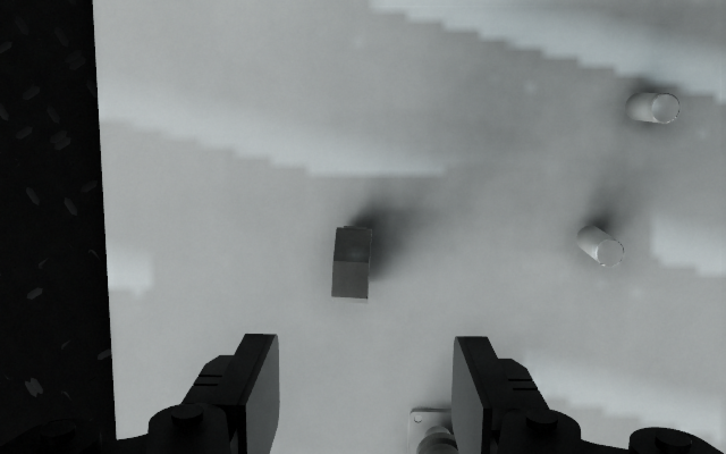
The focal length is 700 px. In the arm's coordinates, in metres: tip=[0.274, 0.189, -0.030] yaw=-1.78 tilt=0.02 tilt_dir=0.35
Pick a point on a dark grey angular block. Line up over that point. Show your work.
Dark grey angular block: pixel (356, 263)
Going straight down, the gripper lands at: (369, 303)
Error right in the picture ~ -0.003 m
Error up in the picture ~ 0.019 m
Picture right, in the arm's axes = (cos(yaw), sin(yaw)) = (cos(-1.78), sin(-1.78)) = (-0.208, -0.978)
Picture up, in the arm's axes = (-sin(yaw), cos(yaw)) = (0.978, -0.208)
Move = error right * picture right + error up * picture up = -0.003 * (-0.208, -0.978) + 0.019 * (0.978, -0.208) = (0.019, -0.001) m
Target = tip + move = (0.274, 0.189) + (0.019, -0.001) = (0.293, 0.188) m
Distance to move = sqrt(0.019**2 + (-0.001)**2) = 0.019 m
Lined up already (within 0.02 m)? 0.019 < 0.02, so yes
